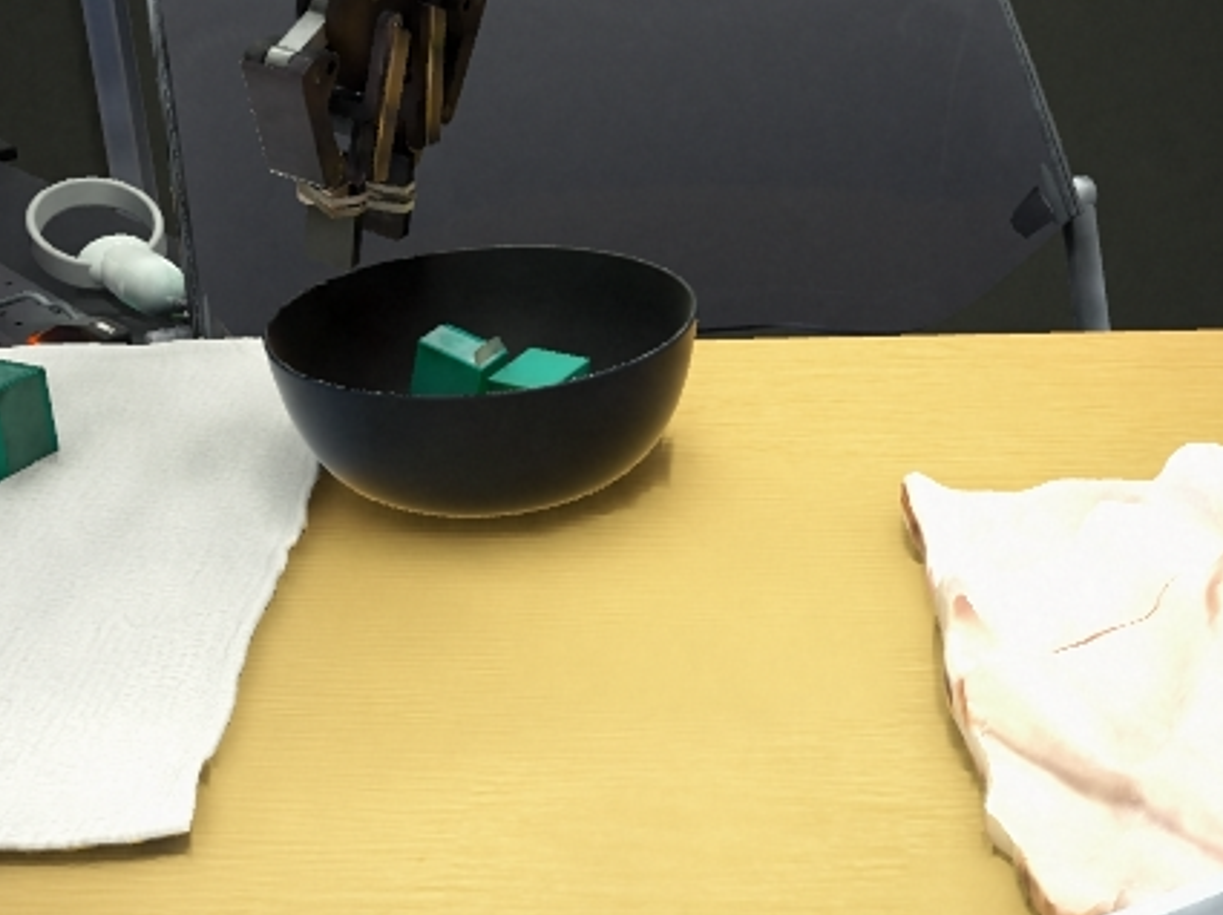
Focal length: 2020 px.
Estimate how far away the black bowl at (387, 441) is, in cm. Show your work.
True span ~ 15.4 cm
Edges: (282, 398), (690, 364)
Span in the image = sqrt((690 - 282)**2 + (398 - 364)**2) = 409 px
Depth = focal length * true span / span in the image = 2020 * 15.4 / 409 = 76.1 cm
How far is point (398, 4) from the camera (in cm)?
76.8
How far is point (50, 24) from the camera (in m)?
2.547
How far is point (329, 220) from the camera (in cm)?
79.7
